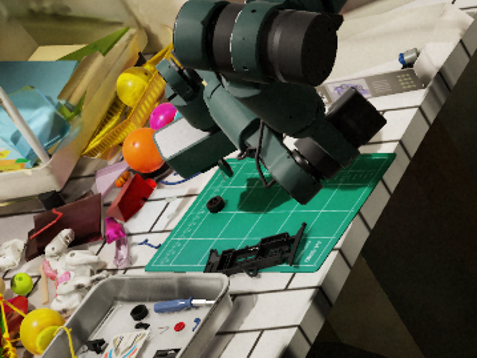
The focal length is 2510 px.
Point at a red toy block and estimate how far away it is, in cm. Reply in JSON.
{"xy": [125, 209], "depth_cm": 342.2}
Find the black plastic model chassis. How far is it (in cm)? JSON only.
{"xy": [274, 242], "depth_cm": 318.7}
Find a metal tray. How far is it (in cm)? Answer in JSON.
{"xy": [101, 313], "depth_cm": 325.3}
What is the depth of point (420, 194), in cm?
372.7
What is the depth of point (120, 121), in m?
3.670
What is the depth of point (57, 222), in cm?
347.8
